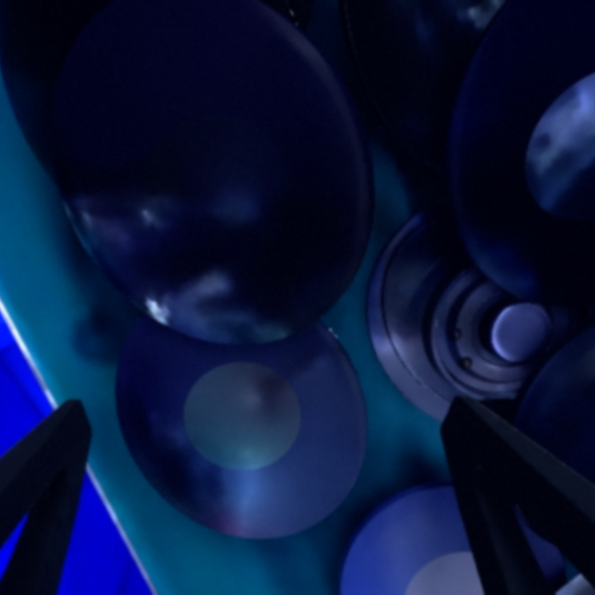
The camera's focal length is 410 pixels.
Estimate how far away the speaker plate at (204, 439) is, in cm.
11.6
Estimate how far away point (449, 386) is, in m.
0.123
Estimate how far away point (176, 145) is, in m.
0.088
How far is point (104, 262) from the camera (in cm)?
9.9
